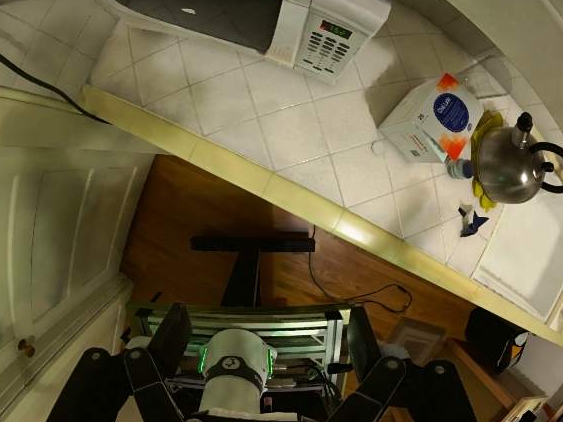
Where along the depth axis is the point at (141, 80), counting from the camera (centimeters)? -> It's about 44.1 cm away.
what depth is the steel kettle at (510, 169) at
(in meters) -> 0.391 m, roughly.
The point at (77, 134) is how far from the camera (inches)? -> I'd estimate 19.7 in.
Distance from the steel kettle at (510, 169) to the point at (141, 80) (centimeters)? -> Roughly 78.7 cm.
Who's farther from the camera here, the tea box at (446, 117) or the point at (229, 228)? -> Farther: the point at (229, 228)
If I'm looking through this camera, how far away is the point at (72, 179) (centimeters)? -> Around 70.9 cm.
